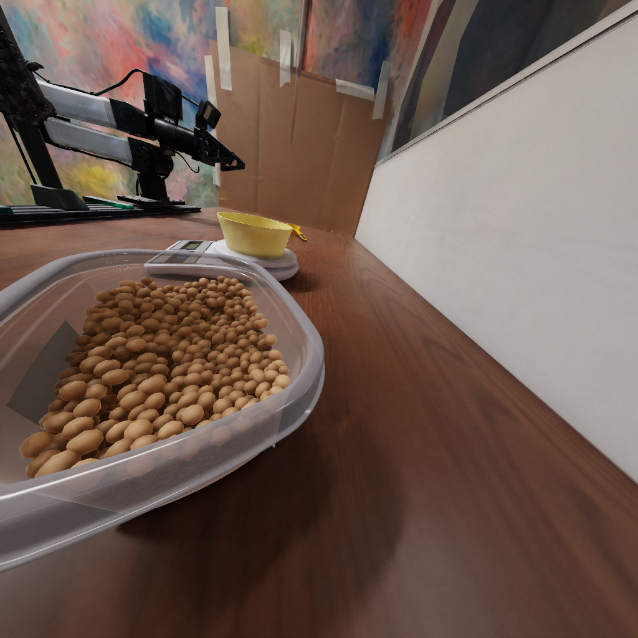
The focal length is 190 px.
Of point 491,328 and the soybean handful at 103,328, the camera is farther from point 491,328.
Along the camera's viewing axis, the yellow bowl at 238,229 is 26.8 cm out.
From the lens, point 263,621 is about 6.8 cm away.
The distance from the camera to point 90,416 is 6.7 cm.
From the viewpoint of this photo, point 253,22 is 74.5 cm away.
